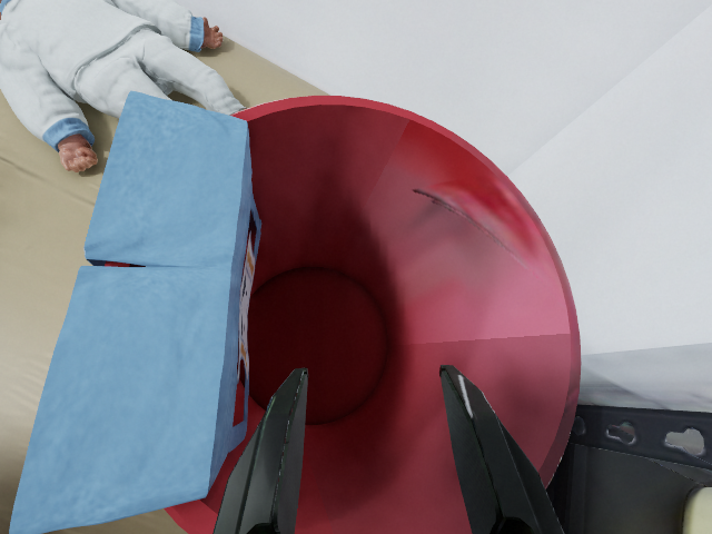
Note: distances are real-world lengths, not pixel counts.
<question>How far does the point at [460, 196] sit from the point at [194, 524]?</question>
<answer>Somewhere around 29.9 cm.</answer>
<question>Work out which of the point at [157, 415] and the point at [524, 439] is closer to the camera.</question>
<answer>The point at [157, 415] is nearer.</answer>
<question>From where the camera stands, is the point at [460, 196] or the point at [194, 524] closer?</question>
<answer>It's the point at [194, 524].</answer>
